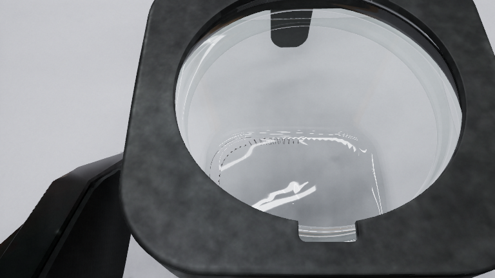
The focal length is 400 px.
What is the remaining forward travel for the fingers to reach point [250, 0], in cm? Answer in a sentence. The axial distance from the jaws to point [250, 0] is 0.9 cm.
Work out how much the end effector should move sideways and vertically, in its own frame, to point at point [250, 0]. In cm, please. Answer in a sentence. The in-plane displacement from the gripper axis to point [250, 0] amounts to 1.4 cm to the left and 3.7 cm up.
